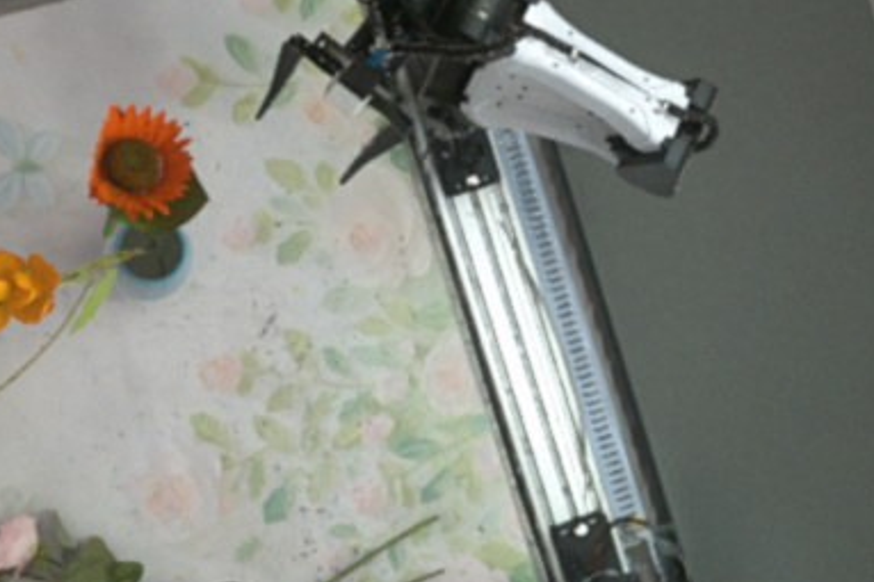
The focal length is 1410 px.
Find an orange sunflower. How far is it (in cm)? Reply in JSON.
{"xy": [163, 172], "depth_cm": 116.5}
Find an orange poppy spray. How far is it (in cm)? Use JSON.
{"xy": [1, 293], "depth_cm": 116.1}
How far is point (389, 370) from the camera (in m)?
1.629
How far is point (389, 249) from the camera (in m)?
1.634
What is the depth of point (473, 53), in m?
1.137
